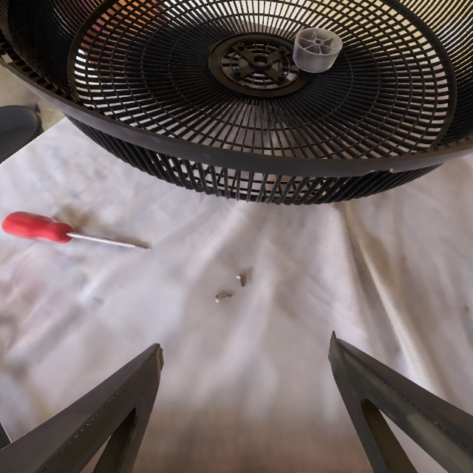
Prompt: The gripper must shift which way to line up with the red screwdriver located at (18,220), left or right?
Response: My answer: left.

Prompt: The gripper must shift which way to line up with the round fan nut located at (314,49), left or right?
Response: My answer: right.

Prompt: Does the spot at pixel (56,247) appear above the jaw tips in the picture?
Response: Yes.

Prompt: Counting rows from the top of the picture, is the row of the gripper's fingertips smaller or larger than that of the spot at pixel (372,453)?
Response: The row number is smaller for the gripper's fingertips.

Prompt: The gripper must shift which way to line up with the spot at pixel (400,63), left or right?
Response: My answer: right.

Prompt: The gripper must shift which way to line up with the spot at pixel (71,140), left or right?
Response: My answer: left.

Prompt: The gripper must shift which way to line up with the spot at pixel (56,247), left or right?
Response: My answer: left.

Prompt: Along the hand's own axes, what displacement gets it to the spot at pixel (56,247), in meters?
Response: The gripper should go 0.166m to the left, 0.022m up and 0.087m forward.

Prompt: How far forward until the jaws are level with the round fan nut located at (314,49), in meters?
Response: Looks like 0.178m.

